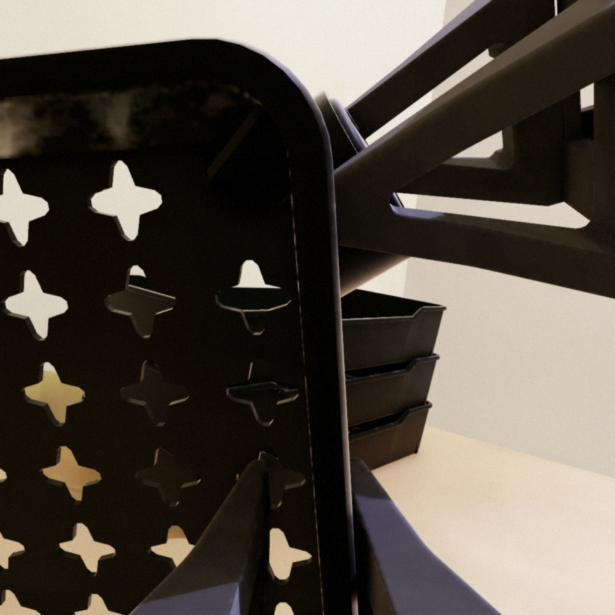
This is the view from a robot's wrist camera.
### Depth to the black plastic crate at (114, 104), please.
7 centimetres

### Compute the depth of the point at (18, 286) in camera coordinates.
12 centimetres

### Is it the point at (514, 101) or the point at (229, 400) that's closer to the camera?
the point at (514, 101)

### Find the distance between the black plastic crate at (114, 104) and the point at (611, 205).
10 centimetres

